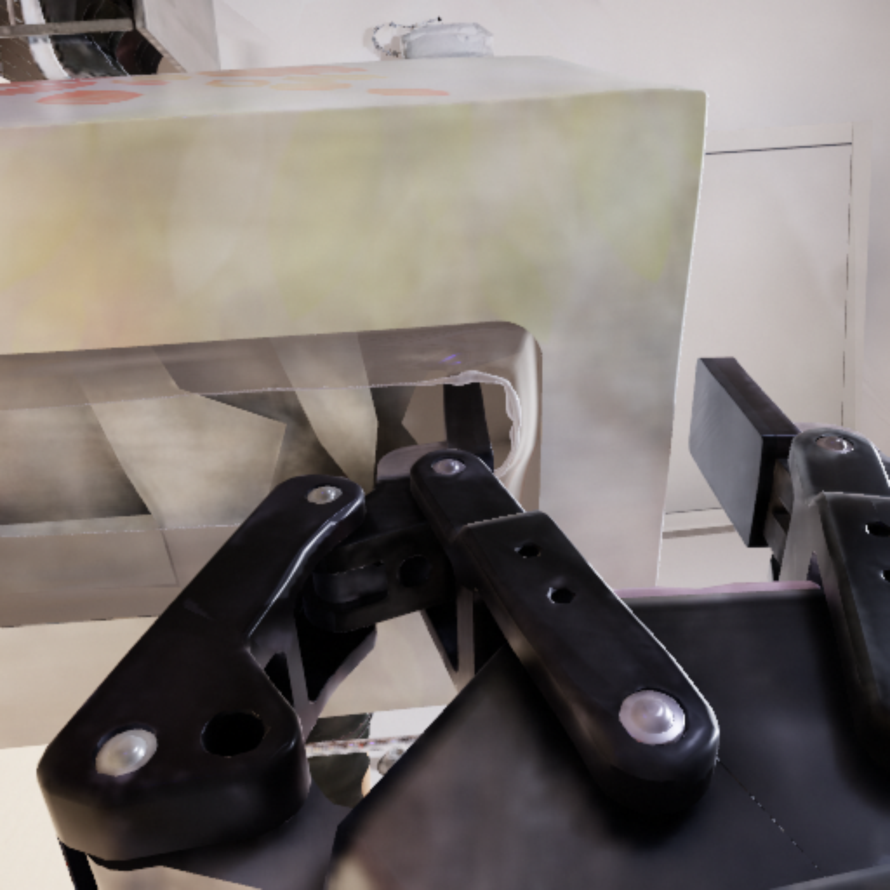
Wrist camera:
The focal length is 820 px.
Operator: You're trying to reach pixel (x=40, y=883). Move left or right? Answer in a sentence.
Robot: The answer is left.
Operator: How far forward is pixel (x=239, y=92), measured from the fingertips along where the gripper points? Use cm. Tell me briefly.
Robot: Still 1.7 cm.
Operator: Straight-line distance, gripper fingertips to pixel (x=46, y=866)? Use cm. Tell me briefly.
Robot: Estimated at 35.2 cm.
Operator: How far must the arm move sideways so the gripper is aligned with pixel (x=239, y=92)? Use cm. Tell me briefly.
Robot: 6.7 cm to the left, roughly.
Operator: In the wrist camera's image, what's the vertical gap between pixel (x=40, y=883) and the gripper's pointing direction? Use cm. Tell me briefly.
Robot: Should be 27.2 cm down.
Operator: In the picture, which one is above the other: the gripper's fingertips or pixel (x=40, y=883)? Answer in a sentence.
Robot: In the picture, the gripper's fingertips are above pixel (x=40, y=883).
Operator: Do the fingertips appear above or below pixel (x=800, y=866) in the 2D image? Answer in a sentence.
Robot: The fingertips appear above pixel (x=800, y=866) in the 2D image.
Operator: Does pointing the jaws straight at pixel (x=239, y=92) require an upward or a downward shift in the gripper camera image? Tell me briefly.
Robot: Up, in the image.
